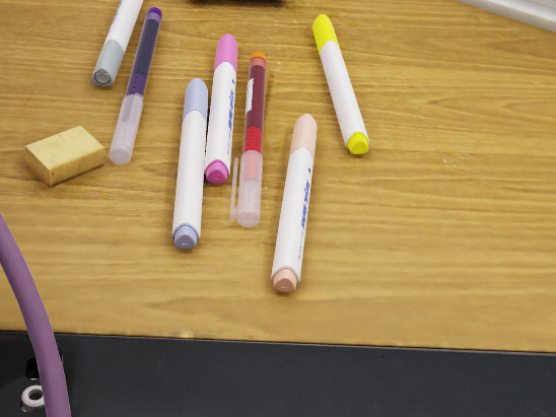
Input: What's the distance from my viewpoint to the peach-capped marker pen @ (294, 247), in millimetres?
Output: 459 mm
Input: distance the pink-capped marker pen @ (223, 71) and the dark purple pen @ (140, 80)
Report lengths in millimetres.
Output: 46 mm
Input: Along the viewing direction, how far away is the pink-capped marker pen @ (223, 71), in millimetres?
Output: 556 mm
Input: Check whether the distance from the camera to the dark purple pen @ (140, 80) exceeds 1000 mm.
Output: no
